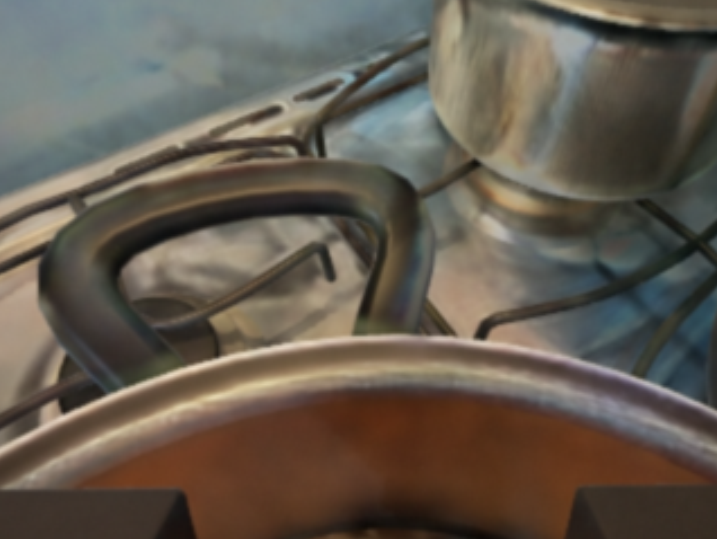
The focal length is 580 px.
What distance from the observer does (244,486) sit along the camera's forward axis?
136 mm

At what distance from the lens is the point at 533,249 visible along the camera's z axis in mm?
306

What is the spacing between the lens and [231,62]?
0.434m

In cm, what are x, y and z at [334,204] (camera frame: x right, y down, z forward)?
(-0.5, -1.5, 12.9)

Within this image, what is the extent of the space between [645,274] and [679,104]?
0.075m

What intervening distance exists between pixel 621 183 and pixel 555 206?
0.053 m

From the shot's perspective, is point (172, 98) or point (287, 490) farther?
point (172, 98)

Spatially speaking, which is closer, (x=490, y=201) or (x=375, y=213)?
(x=375, y=213)

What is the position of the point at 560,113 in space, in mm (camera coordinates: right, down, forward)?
(81, -62, 221)

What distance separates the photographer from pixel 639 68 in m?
0.194

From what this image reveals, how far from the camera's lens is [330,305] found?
295mm

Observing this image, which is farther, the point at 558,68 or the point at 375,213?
the point at 558,68

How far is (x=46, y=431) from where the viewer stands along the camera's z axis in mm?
100

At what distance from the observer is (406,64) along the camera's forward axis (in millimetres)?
384

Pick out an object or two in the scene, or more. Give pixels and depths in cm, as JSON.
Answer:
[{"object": "small steel saucepan", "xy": [605, 73], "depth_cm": 19.9}]

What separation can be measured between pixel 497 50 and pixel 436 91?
0.063 meters

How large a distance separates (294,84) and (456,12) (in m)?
0.170

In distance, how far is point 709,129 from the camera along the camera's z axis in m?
0.223
